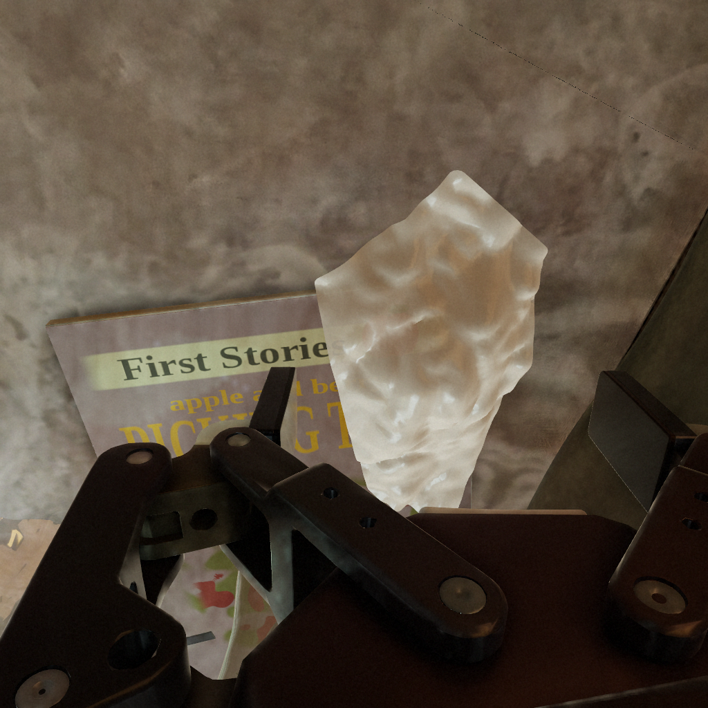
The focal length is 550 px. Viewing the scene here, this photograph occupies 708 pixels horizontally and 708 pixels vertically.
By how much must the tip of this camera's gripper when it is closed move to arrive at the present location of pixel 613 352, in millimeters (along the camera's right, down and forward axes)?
(78, -9, 50)

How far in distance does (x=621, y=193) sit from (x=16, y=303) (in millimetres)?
214

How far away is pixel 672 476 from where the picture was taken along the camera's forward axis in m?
0.096

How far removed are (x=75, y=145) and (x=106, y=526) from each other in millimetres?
132

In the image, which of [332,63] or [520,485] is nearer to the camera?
[332,63]

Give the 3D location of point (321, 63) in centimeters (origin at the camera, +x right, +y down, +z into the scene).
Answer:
(-1.0, -8.7, 16.5)

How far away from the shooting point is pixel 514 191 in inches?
7.36

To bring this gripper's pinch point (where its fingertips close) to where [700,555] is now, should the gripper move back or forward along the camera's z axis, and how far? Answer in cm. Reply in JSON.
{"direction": "back", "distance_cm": 9.3}

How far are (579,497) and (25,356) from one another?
21.1 cm

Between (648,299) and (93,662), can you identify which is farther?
(648,299)

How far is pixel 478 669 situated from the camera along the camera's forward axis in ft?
0.221

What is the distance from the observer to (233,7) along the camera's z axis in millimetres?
156

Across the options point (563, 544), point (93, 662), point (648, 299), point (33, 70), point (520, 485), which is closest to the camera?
point (93, 662)

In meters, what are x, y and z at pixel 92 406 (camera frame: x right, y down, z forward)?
(-0.099, 0.020, 0.209)

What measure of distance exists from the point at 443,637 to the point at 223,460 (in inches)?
2.15

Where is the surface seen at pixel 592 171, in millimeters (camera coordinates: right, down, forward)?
(81, -62, 185)

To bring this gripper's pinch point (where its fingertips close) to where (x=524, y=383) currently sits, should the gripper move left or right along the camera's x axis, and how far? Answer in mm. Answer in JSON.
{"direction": "right", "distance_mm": 44}

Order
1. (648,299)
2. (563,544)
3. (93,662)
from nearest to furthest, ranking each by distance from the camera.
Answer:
(93,662)
(563,544)
(648,299)

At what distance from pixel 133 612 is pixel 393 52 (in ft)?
0.525

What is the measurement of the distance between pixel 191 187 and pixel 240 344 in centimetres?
5.7

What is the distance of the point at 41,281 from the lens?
0.190m

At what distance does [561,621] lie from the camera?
0.075m

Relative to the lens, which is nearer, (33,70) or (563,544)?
(563,544)

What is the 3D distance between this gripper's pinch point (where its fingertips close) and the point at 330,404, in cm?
5.9

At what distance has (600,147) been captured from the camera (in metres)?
0.182

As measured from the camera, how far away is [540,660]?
0.069m

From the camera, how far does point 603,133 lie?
18.0 centimetres
